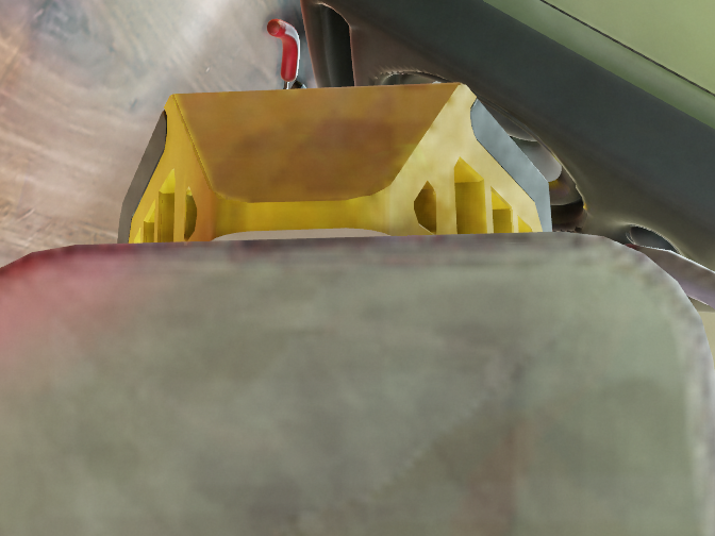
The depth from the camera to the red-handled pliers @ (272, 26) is 595 mm.
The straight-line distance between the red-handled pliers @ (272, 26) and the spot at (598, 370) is 521 mm.
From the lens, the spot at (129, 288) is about 97 mm away.
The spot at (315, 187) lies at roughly 106 mm from the camera.
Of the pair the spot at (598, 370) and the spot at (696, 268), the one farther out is the spot at (696, 268).
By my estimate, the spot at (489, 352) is 95 mm from the camera.
